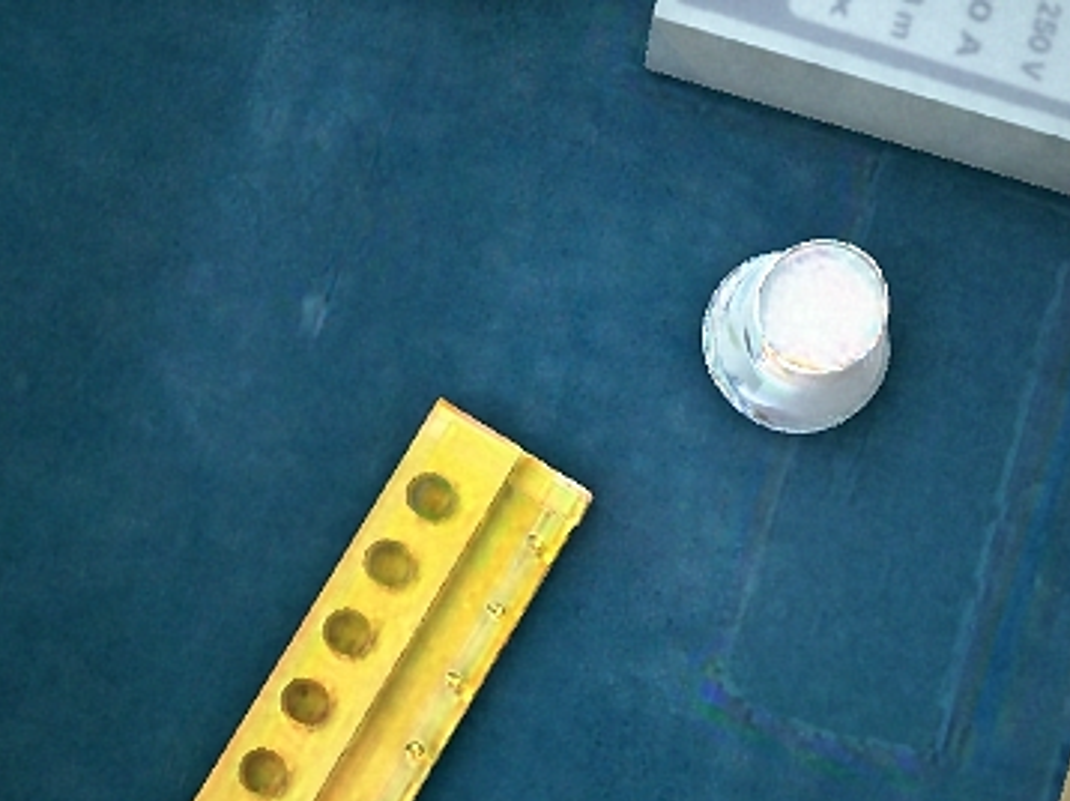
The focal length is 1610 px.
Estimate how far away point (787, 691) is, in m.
0.66
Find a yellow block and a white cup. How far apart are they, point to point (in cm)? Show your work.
Yellow block: pixel (375, 739), depth ~ 64.3 cm
White cup: pixel (817, 342), depth ~ 59.0 cm
Difference in the image plane ~ 23.1 cm
Depth difference = 64.3 - 59.0 = 5.3 cm
Straight-line distance = sqrt(difference in the image plane**2 + depth difference**2) = sqrt(23.1**2 + 5.3**2) = 23.7 cm
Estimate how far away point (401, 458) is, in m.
0.67
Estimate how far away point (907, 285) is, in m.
0.68
